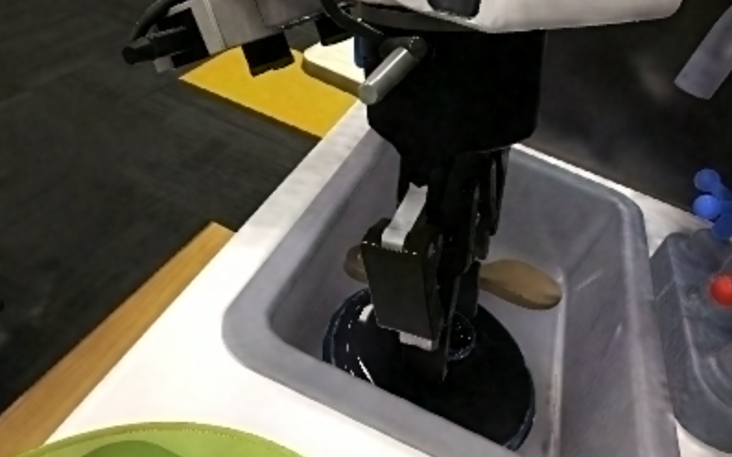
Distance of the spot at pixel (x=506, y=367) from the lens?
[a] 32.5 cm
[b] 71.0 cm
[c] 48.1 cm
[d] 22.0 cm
a
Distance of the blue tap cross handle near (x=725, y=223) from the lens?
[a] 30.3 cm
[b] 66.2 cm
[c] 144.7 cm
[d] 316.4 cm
a
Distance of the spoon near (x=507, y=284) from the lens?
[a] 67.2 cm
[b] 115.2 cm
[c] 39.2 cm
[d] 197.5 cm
c
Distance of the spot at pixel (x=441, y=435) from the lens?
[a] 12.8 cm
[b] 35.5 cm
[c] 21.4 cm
c
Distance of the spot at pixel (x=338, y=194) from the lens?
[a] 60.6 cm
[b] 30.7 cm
b
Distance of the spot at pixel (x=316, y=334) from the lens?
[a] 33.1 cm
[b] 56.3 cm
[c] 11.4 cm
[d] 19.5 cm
a
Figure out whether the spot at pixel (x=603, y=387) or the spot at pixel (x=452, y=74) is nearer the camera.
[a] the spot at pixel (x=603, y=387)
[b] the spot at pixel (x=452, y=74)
b
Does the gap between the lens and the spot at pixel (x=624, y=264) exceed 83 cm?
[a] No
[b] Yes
a
